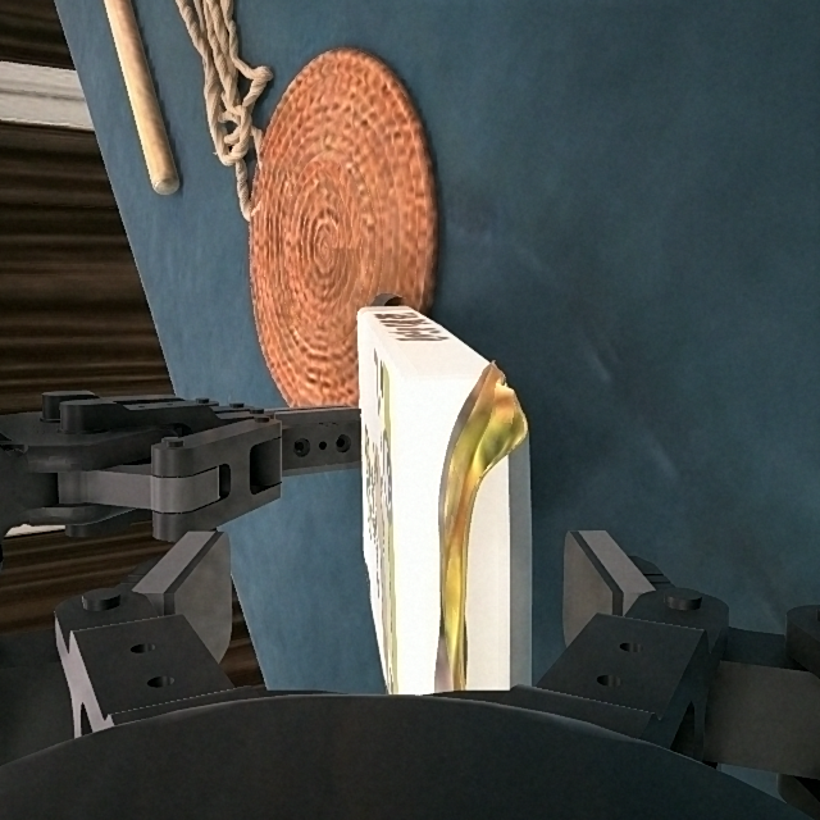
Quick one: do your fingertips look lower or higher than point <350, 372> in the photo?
The fingertips are lower in the photo.

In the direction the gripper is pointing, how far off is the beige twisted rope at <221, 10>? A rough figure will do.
Something like 32cm.

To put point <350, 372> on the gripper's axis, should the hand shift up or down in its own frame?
The gripper should go up.

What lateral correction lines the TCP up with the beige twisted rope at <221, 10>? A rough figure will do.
About 9cm left, I think.

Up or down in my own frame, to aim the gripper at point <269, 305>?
Move the gripper up.

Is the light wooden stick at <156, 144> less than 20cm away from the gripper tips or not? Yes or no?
no

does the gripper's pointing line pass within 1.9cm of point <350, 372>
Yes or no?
no

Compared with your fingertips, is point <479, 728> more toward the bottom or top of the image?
Point <479, 728> is nearer the bottom of the image than the fingertips.

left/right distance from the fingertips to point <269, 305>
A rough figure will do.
Best guess: 6cm left.

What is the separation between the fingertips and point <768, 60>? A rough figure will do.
Something like 14cm.

